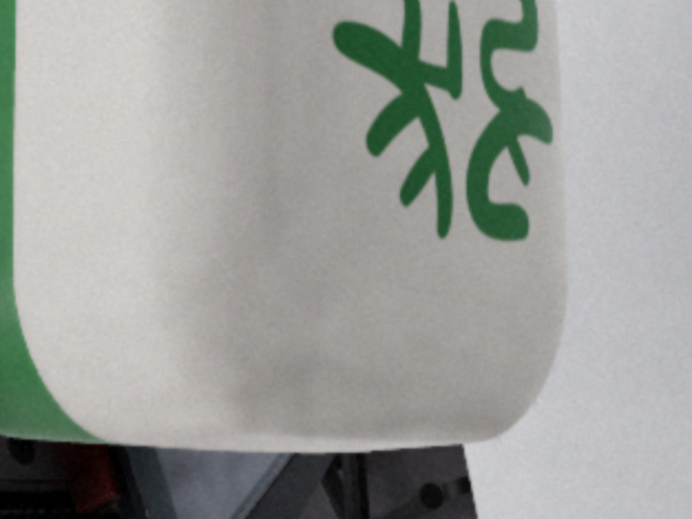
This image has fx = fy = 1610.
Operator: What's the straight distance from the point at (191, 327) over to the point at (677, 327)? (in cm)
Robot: Around 23.9 cm.
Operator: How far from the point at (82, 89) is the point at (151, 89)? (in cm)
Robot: Around 0.9 cm.
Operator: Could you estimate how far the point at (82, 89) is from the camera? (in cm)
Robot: Around 16.8 cm.
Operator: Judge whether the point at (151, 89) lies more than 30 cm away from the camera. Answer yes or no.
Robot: No.
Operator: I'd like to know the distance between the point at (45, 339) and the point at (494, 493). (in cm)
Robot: Around 36.1 cm.
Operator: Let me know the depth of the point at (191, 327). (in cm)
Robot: Around 16.2 cm.
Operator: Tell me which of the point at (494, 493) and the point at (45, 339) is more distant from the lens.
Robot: The point at (494, 493).
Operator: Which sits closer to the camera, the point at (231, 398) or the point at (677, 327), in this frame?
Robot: The point at (231, 398).
